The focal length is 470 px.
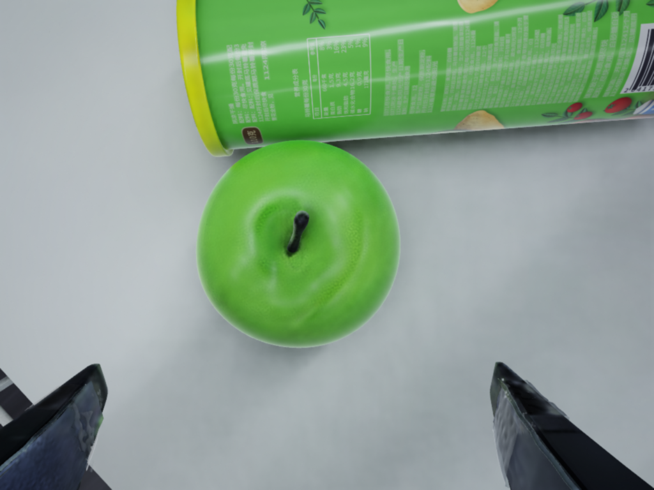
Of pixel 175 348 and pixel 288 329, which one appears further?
pixel 175 348

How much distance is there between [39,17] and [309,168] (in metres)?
0.184

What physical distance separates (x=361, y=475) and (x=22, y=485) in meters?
0.167

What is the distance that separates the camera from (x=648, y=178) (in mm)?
228

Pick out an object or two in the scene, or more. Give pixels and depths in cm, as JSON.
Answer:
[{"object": "green apple", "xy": [303, 279], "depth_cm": 15.6}]

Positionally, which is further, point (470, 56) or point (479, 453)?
point (479, 453)

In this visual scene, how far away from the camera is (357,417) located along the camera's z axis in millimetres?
221

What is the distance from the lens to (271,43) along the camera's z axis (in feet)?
0.538

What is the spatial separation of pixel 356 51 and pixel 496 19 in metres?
0.050

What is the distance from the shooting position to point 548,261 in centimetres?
22.5

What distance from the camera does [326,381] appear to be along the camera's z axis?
0.222 m

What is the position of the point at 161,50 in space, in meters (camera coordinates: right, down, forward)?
(-0.083, -0.098, 0.235)

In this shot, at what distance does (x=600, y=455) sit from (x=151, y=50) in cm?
24.6

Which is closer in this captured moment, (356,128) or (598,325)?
(356,128)

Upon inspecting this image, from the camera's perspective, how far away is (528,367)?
0.222m

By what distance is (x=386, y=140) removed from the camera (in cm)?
23.1

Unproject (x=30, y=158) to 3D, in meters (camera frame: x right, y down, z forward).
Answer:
(-0.147, -0.043, 0.232)

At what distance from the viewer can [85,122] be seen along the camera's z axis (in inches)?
9.17
